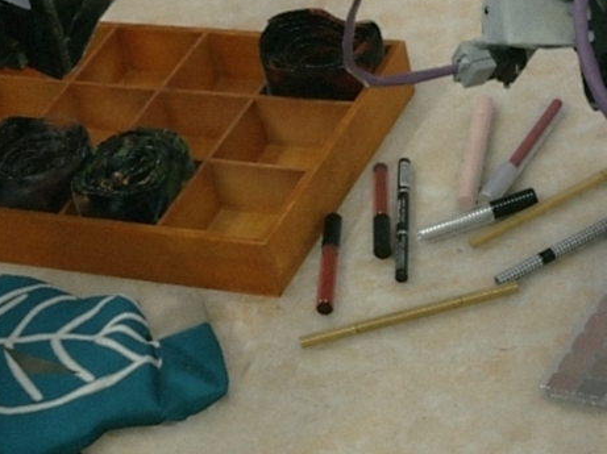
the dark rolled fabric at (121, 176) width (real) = 0.09 m
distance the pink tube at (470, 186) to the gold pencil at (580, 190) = 0.08 m
